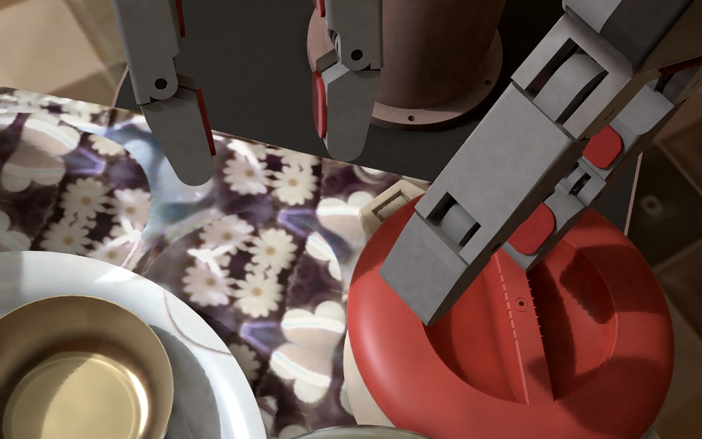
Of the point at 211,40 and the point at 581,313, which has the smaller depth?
The point at 581,313.
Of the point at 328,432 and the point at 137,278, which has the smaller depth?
The point at 328,432.
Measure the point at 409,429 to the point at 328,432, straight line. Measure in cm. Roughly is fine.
5 cm.
